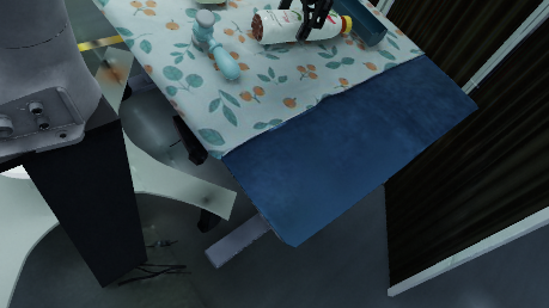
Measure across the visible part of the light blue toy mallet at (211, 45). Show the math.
Physical span ≈ 12.0 cm
Edges: (196, 14), (227, 78)
Span in the image = √((227 - 196)² + (78 - 14)²) = 71 px
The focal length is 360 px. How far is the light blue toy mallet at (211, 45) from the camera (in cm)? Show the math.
Depth = focal length × physical span / span in the image = 360 × 12.0 / 71 = 60.8 cm
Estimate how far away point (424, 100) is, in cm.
80.1
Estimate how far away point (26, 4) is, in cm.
36.4
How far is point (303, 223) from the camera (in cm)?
55.2
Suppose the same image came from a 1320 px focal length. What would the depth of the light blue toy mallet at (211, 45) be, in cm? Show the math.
Depth = focal length × physical span / span in the image = 1320 × 12.0 / 71 = 223.1 cm
